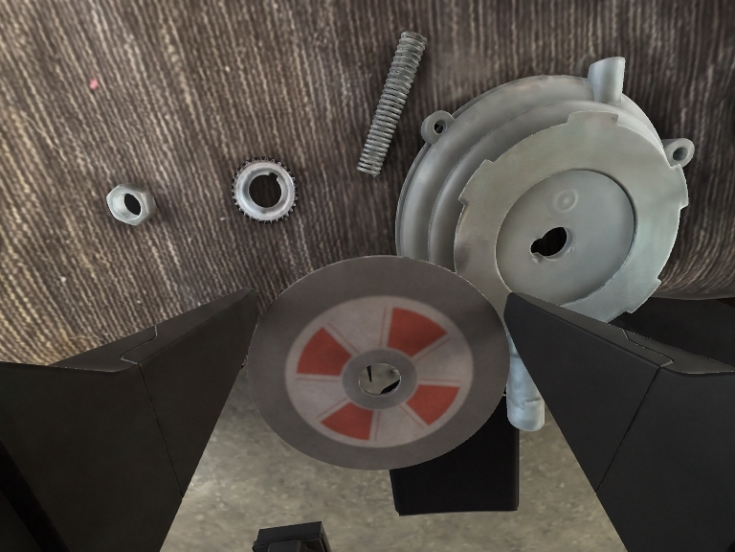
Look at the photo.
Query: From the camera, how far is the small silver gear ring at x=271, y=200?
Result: about 0.170 m
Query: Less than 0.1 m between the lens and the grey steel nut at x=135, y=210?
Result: nope
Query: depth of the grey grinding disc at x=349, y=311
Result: about 0.108 m
